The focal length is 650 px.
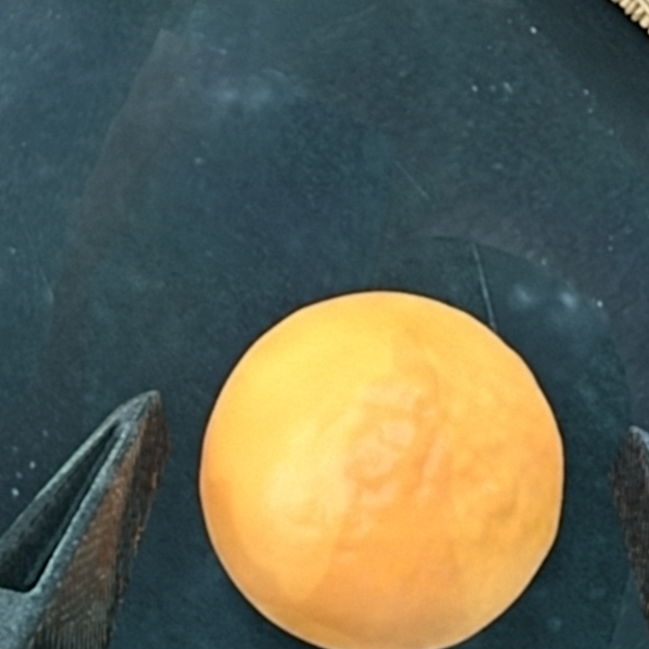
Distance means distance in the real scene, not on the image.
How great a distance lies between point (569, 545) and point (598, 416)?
0.117 feet

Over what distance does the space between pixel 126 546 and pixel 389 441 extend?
0.153 ft

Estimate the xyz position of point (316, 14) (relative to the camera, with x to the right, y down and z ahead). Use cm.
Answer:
(-0.2, -8.6, 16.5)

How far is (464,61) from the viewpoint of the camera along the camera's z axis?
0.535 ft

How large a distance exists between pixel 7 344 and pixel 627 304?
0.552ft

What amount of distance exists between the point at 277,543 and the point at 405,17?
0.140 metres

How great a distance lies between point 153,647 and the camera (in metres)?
0.161

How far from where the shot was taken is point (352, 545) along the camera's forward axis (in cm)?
8.9

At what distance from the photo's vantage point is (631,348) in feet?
0.521

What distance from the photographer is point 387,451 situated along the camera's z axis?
8.9 cm

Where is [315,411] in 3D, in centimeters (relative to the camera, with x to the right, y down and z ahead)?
(-0.1, 1.3, 9.5)

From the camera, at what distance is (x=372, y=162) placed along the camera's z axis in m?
0.163

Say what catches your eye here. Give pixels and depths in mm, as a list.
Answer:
- round orange food [379, 510]: 88 mm

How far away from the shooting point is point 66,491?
9.2 centimetres

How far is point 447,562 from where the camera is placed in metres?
0.089
